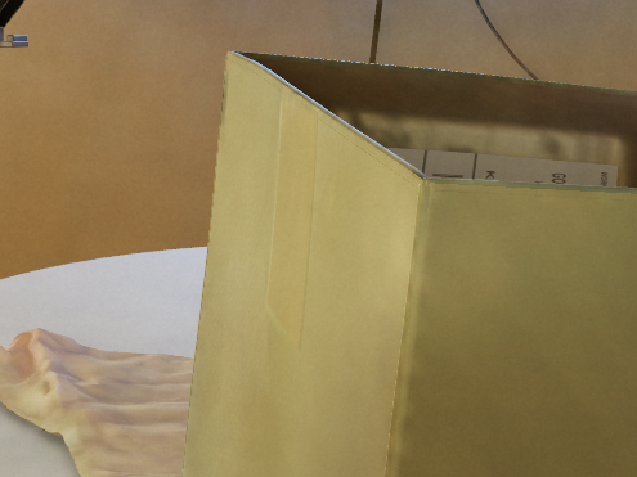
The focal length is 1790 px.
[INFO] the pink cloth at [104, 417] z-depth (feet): 4
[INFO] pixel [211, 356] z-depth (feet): 3
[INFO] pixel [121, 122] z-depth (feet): 9
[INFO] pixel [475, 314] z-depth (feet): 2
